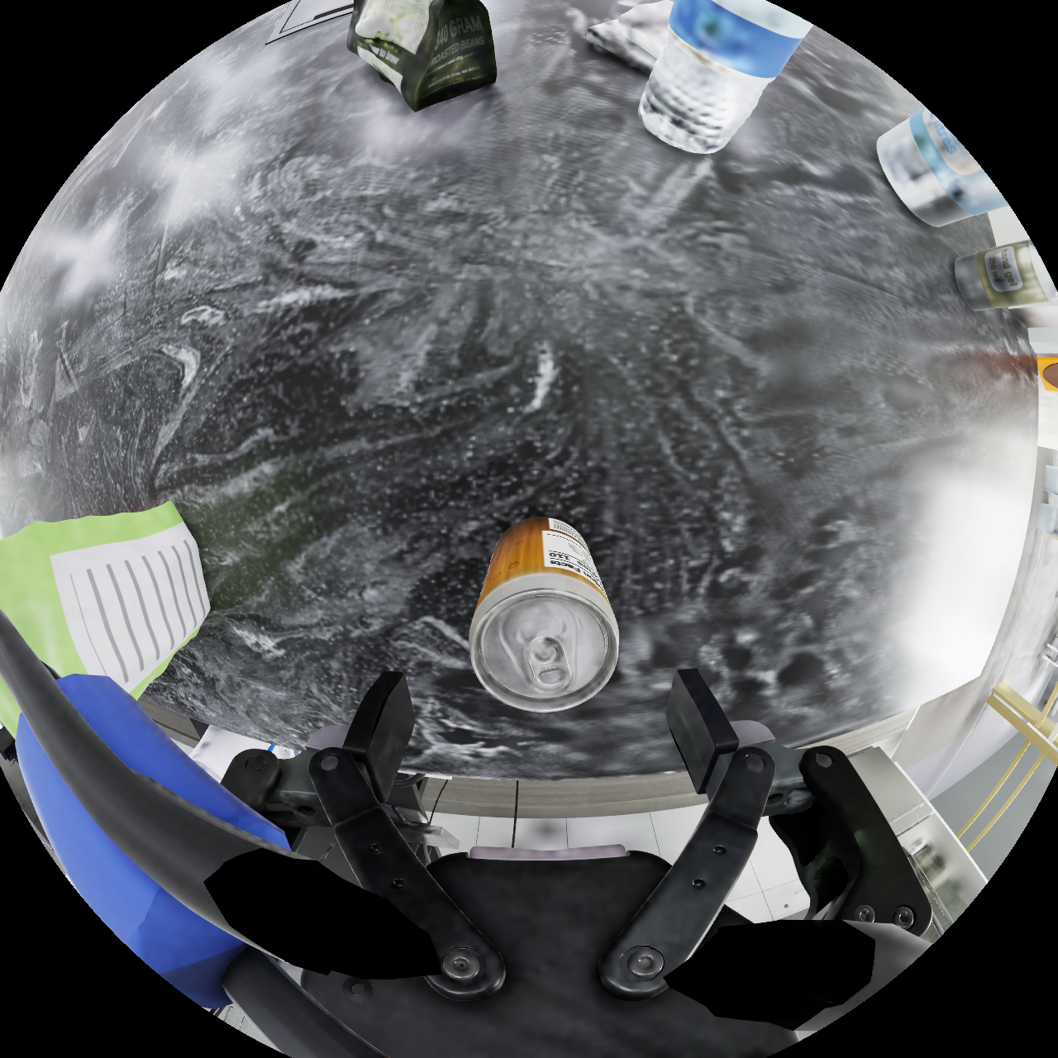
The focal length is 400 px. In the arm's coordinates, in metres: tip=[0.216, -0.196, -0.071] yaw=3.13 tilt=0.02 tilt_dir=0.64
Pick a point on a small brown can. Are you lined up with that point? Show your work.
Small brown can: at (559, 613)
Spot straight below the gripper: (540, 664)
Offset right in the image ≈ 0.007 m
Offset up in the image ≈ 0.020 m
Image right, in the arm's axes = (cos(yaw), sin(yaw)) = (cos(3.13), sin(3.13)) = (-1.000, 0.012)
Image up, in the arm's axes = (-sin(yaw), cos(yaw)) = (-0.012, -1.000)
Move = offset right × image right + offset up × image up = 0.007 × (-1.000, 0.012) + 0.020 × (-0.012, -1.000) = (-0.007, -0.020) m
New position = tip + move = (0.216, -0.196) + (-0.007, -0.020) = (0.209, -0.216) m
Length of the move = √((-0.007)² + (-0.020)²) = 0.021 m
Lined up (within 0.02 m)? 0.021 ≥ 0.02, so no
